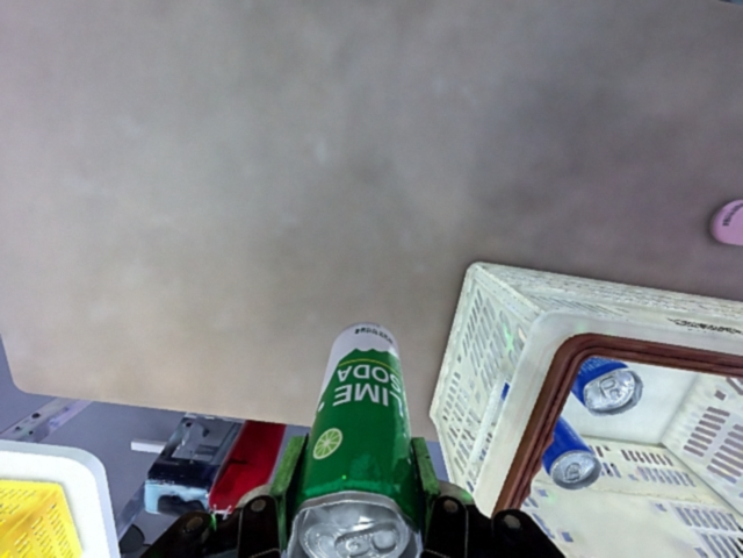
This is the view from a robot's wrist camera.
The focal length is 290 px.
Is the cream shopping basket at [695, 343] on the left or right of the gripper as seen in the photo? Right.
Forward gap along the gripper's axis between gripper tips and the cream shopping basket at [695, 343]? 5.3 centimeters.
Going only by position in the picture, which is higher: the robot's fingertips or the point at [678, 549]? The robot's fingertips.
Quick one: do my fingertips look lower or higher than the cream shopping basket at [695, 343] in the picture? Lower.
